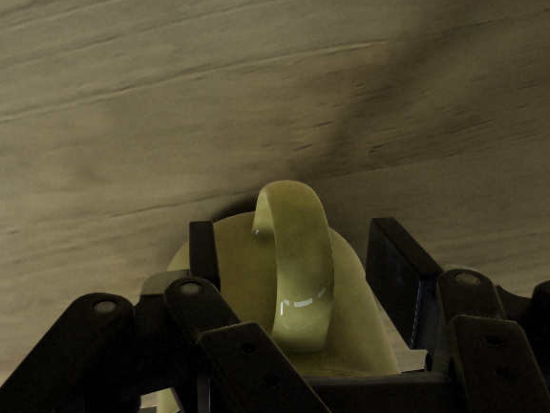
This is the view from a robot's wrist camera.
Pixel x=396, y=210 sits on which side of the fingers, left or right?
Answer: right
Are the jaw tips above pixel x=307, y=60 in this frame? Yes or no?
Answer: No
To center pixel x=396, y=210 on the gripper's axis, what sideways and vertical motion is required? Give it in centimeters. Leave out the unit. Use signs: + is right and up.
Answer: +5.5, -1.1
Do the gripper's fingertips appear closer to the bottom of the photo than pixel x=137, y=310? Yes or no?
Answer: No
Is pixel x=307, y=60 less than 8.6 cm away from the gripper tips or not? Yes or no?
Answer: Yes
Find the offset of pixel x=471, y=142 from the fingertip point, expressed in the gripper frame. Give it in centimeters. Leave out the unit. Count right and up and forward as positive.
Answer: +7.5, +2.0, +4.5
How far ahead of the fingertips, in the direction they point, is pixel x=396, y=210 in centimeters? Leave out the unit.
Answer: 5.5
